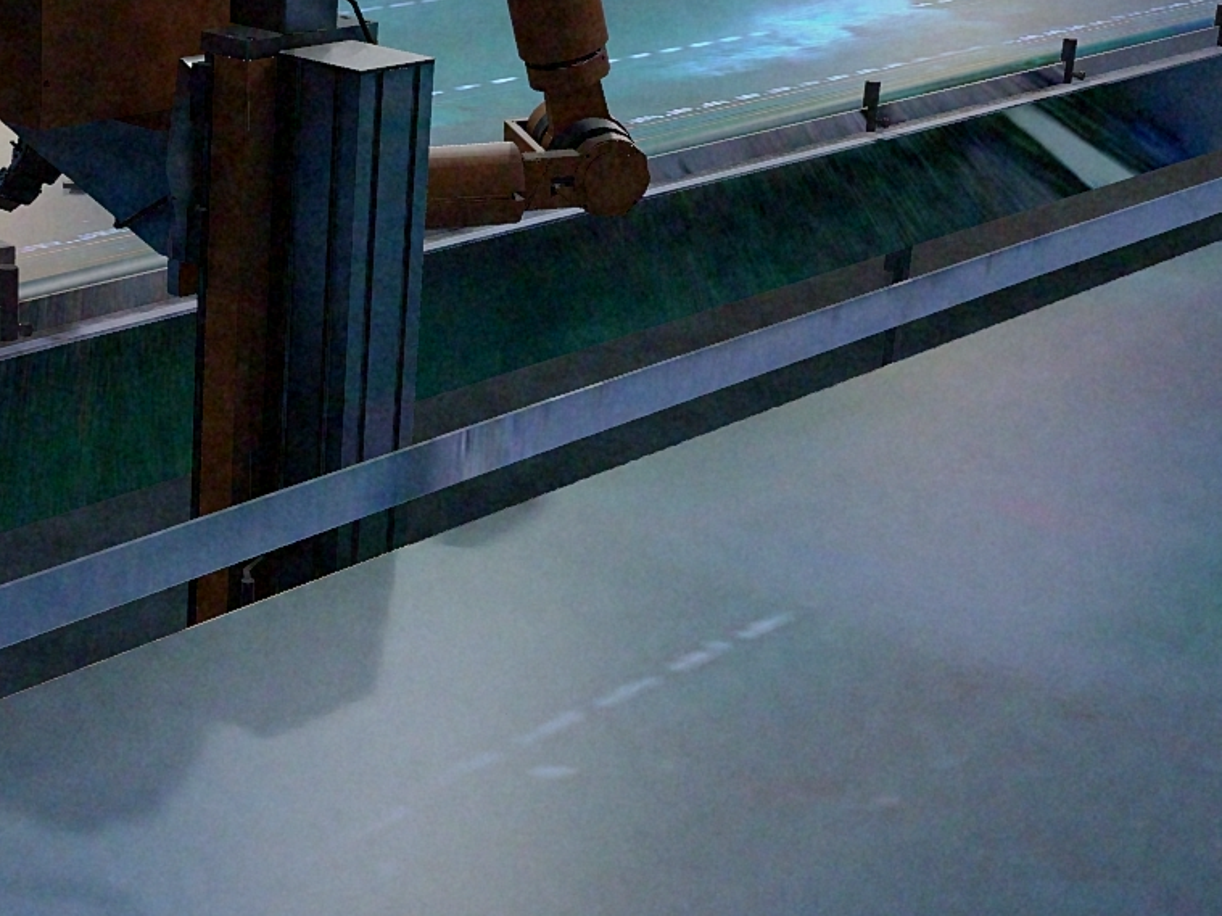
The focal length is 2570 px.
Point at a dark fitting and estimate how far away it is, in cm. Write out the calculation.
Position in the image: (8, 313)
Opposite edges: (7, 264), (17, 339)
Span in the image = √((17 - 7)² + (339 - 264)²) = 76 px
Real span ≈ 6.8 cm
Depth = focal length · real span / span in the image = 2570 · 6.8 / 76 = 229.9 cm
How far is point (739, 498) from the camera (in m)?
1.906
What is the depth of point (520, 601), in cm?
169.6
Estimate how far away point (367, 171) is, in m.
1.803
